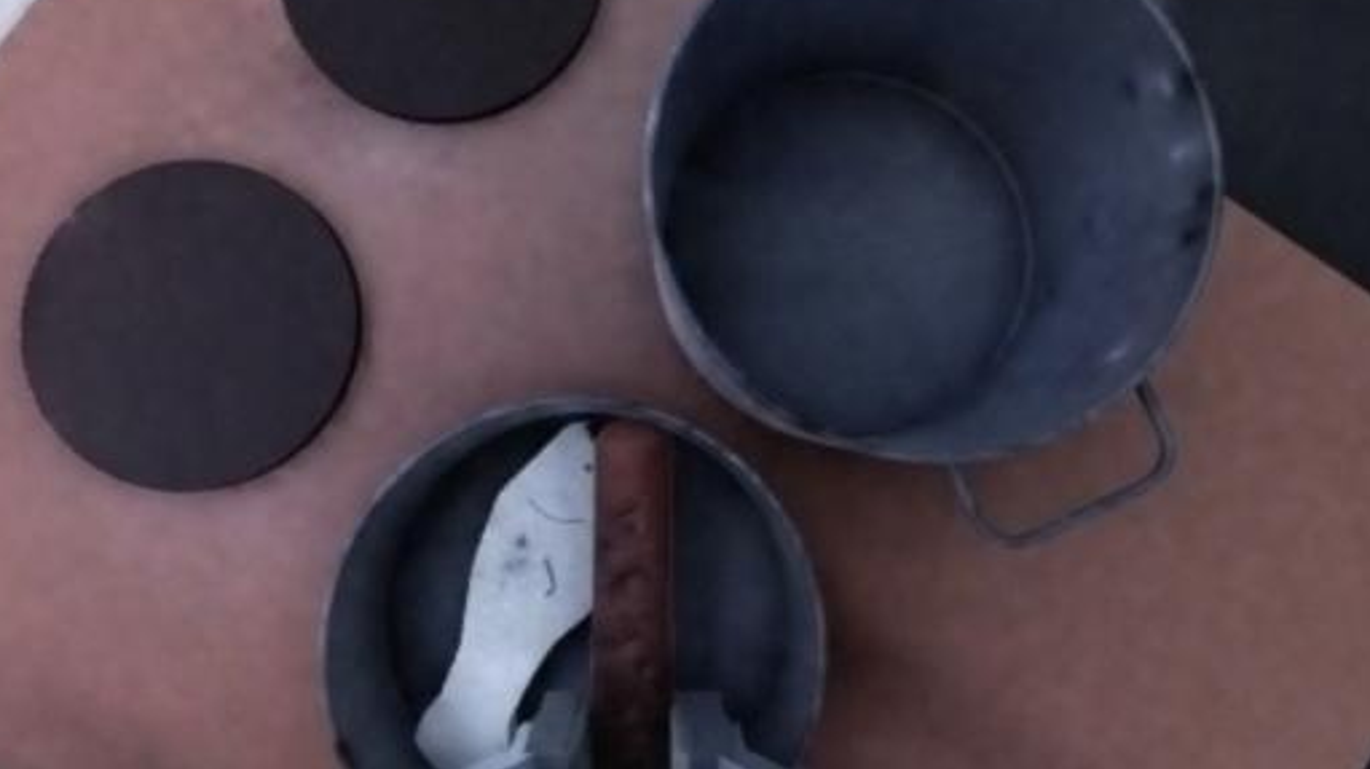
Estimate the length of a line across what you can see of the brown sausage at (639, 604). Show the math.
Real size ≈ 1.8 cm
Opposite edges: (593, 604), (672, 604)
Apparent size = 672 − 593 = 79 px
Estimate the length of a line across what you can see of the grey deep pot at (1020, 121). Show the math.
Real size ≈ 12.2 cm
Opposite edges: (646, 133), (1216, 247)
Apparent size = √((1216 − 646)² + (247 − 133)²) = 581 px
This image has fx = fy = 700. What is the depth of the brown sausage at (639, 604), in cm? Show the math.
Distance from the camera = focal length × real size ÷ apparent size = 700 × 1.8 ÷ 79 = 15.9 cm
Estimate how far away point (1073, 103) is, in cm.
17.5
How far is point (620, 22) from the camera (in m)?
0.22
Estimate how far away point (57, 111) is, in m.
0.21
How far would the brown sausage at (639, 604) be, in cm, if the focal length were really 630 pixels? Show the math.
Distance from the camera = focal length × real size ÷ apparent size = 630 × 1.8 ÷ 79 = 14.4 cm
